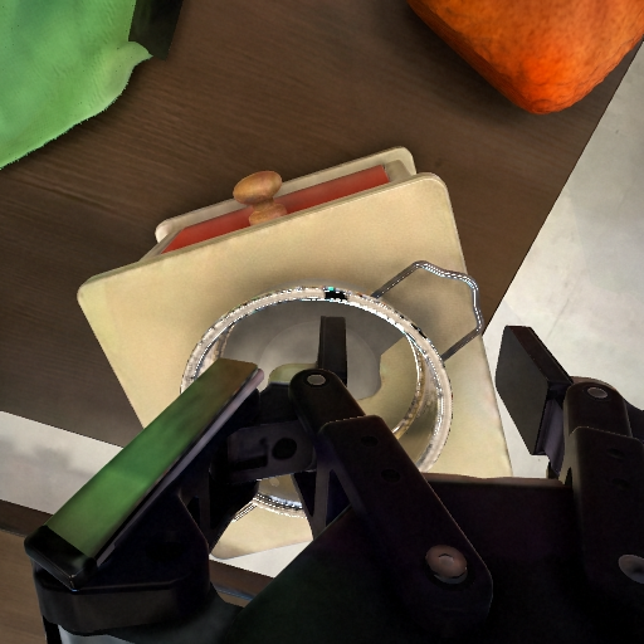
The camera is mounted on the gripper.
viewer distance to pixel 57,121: 28.5 cm
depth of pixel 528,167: 29.7 cm
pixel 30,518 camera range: 25.3 cm
